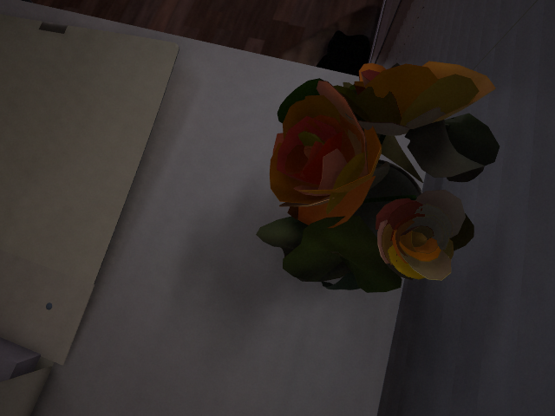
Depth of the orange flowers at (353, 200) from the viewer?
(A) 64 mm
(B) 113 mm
(B)

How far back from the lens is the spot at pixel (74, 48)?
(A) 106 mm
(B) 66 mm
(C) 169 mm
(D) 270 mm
(D)

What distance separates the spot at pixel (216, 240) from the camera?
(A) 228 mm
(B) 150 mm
(A)

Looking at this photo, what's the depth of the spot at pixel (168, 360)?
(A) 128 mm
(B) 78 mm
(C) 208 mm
(C)

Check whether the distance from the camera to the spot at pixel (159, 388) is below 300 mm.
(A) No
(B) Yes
(B)

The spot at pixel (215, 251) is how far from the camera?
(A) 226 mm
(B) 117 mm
(A)

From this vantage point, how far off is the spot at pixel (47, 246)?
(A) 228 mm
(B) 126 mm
(A)

